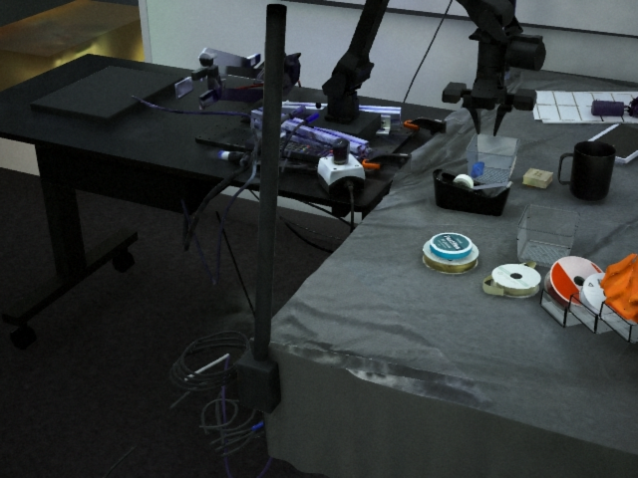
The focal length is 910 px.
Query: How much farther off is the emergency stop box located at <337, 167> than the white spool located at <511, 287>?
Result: approximately 0.35 meters
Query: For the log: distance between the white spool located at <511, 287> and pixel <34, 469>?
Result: approximately 1.32 meters
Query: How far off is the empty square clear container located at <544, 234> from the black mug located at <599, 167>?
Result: approximately 0.31 meters
